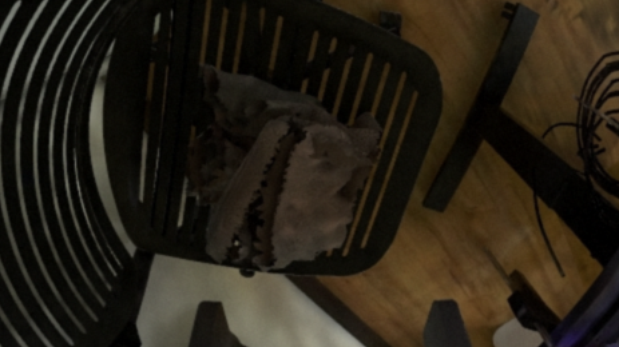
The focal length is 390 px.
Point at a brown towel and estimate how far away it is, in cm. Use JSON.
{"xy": [258, 167], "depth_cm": 39.5}
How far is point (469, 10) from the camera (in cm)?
93.7
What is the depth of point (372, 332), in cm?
132.2
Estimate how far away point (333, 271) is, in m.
0.618
